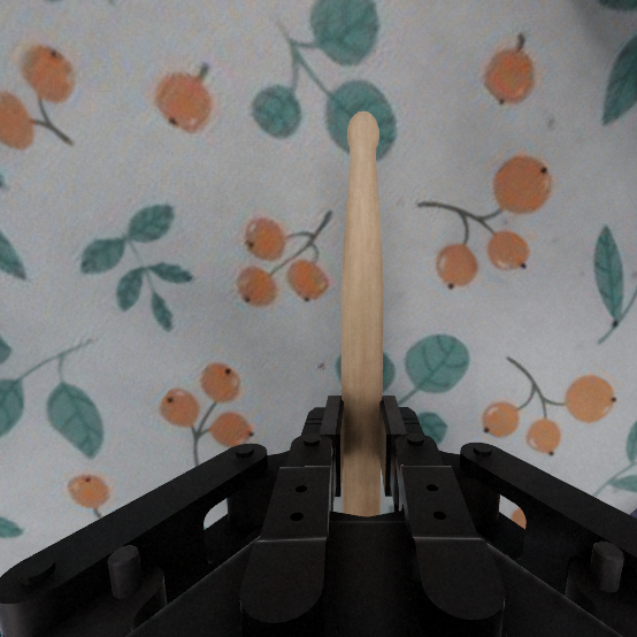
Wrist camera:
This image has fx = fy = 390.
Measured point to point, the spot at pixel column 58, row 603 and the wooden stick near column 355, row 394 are 9.5 centimeters apart.
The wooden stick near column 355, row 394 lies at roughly 14.2 centimeters from the camera.
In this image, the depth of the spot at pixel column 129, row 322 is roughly 21.3 centimeters.
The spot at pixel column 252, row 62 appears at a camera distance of 18.4 centimeters.
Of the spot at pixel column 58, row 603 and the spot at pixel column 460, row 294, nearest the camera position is the spot at pixel column 58, row 603.
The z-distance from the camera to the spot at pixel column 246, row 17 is 18.1 centimeters.
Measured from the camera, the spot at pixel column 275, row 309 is 20.5 centimeters away.
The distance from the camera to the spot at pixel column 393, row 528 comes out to 7.7 centimeters.
